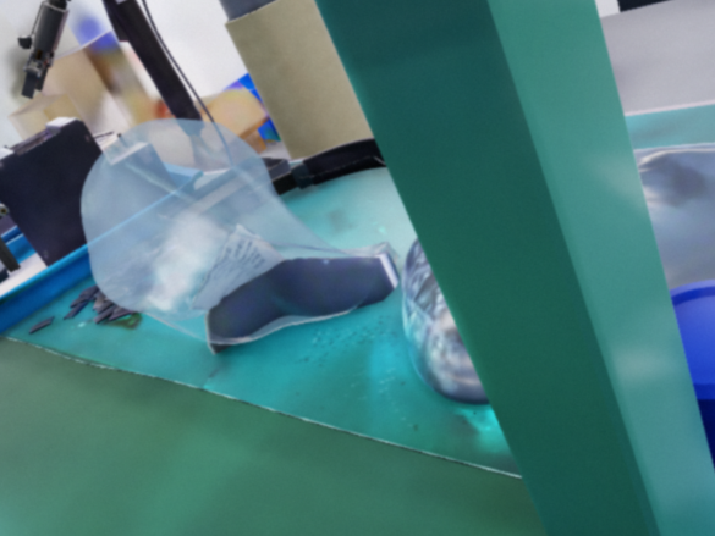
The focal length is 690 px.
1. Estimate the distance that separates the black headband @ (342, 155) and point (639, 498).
Somewhere around 0.587 m.
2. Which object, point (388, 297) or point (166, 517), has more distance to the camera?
I'd go with point (388, 297).
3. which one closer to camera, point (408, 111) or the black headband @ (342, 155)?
Point (408, 111) is closest.
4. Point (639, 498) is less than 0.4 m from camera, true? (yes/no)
yes
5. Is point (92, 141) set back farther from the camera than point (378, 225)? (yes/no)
yes
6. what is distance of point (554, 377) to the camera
It's roughly 0.197 m from the lens.
